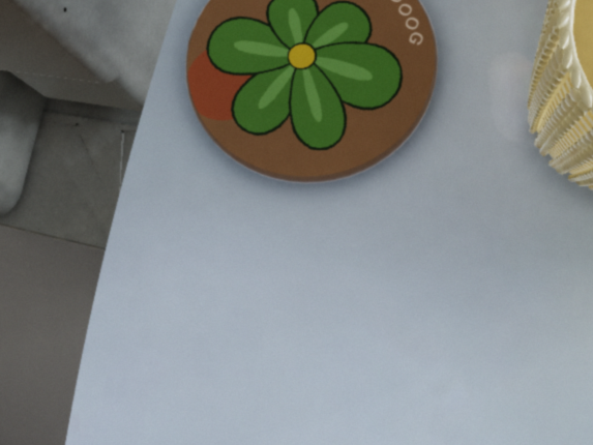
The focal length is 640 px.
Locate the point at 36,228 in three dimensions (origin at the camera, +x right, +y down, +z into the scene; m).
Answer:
(-0.327, 0.009, 0.765)

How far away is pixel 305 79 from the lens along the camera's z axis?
9.30 inches

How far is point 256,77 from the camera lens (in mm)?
238

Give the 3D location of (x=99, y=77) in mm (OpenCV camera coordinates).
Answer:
(-193, -140, 597)

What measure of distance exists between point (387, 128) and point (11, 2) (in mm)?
345

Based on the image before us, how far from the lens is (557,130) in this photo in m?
0.173

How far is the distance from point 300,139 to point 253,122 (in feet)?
0.063

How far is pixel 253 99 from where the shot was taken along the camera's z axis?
23.7 cm

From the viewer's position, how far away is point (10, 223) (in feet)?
2.527

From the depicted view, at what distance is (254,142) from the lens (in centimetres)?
23.5

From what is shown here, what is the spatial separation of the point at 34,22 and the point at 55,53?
0.236ft

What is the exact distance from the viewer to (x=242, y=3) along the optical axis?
0.799 feet

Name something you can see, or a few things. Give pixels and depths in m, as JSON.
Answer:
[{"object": "brown round coaster", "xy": [262, 65], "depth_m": 0.239}]

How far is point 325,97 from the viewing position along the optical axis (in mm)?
234
